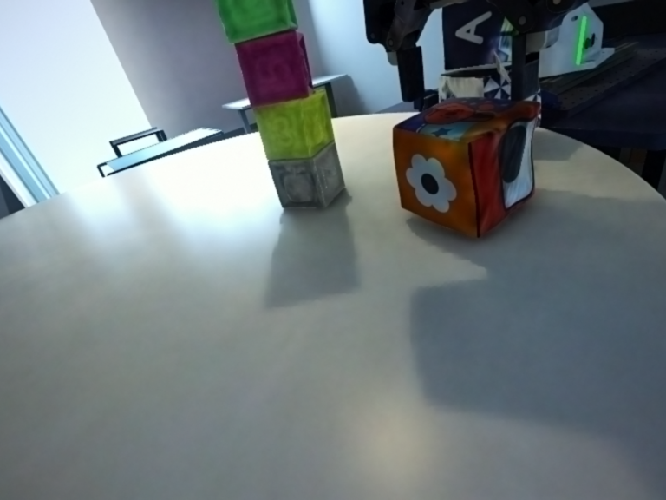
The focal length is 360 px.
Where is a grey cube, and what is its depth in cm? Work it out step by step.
Position in the image: (297, 186)
Edge pixels: (276, 190), (341, 169)
Size in the image = sqrt((341 - 276)^2 + (190 - 169)^2) = 68 px
True size ≈ 7.6 cm
Depth = focal length * true size / size in the image = 360 * 7.6 / 68 = 40.2 cm
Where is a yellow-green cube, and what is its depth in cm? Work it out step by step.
Position in the image: (310, 130)
Edge pixels: (261, 138), (331, 118)
Size in the image = sqrt((331 - 261)^2 + (138 - 118)^2) = 73 px
True size ≈ 7.5 cm
Depth = focal length * true size / size in the image = 360 * 7.5 / 73 = 37.0 cm
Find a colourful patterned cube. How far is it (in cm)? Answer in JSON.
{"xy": [438, 159], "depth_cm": 24.9}
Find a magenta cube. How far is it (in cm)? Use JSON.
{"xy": [265, 73], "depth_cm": 32.1}
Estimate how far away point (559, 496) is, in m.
0.125
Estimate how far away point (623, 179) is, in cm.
29.8
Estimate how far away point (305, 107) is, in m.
0.339
